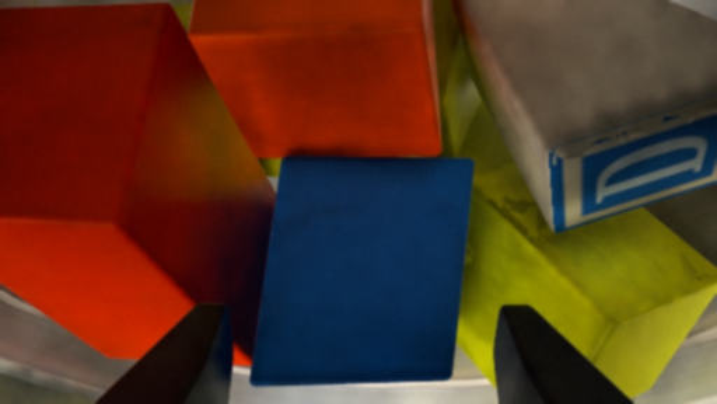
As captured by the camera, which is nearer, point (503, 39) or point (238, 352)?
point (503, 39)

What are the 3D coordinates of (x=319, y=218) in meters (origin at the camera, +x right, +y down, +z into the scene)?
(-0.006, 0.002, 0.116)

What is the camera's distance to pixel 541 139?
103mm

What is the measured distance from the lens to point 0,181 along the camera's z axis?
10.1 cm

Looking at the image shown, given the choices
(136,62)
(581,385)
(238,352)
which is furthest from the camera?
(238,352)

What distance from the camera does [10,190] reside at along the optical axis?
0.101 metres

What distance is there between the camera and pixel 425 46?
95 mm

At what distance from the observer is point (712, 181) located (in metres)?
0.122

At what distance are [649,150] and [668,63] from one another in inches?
0.46

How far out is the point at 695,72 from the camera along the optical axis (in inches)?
4.01

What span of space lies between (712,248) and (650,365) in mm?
22

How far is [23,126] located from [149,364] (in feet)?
0.122

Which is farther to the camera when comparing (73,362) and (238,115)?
(73,362)

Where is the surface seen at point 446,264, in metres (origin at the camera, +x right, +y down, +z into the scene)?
(0.013, 0.009, 0.117)

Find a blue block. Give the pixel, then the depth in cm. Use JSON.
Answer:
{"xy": [371, 323], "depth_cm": 11.4}

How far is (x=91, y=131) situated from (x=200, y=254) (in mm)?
27

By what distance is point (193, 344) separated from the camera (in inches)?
3.77

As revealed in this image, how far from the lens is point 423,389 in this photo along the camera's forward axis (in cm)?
17.5
